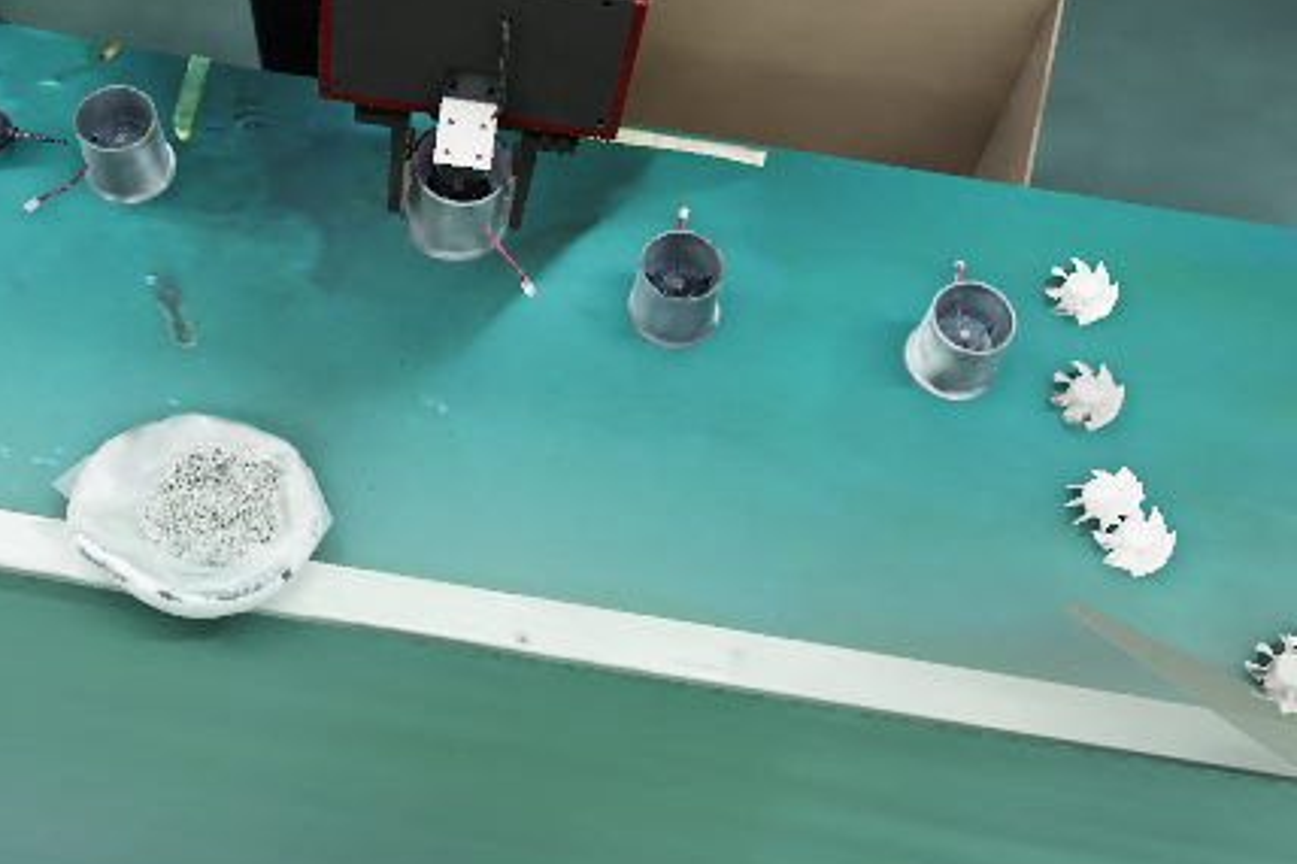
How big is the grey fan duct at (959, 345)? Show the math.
Real size ≈ 7.7 cm
Endpoints: (928, 394), (996, 289)
Size in pixels = √((996 − 928)² + (394 − 289)²) = 125 px
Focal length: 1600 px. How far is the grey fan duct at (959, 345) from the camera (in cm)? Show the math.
Distance from the camera = focal length × real size / size in pixels = 1600 × 7.7 / 125 = 98.6 cm
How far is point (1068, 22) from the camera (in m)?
2.101
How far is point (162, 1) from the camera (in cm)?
207.2
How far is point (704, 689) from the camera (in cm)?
92.9
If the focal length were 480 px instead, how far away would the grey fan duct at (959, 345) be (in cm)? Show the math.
Distance from the camera = focal length × real size / size in pixels = 480 × 7.7 / 125 = 29.6 cm
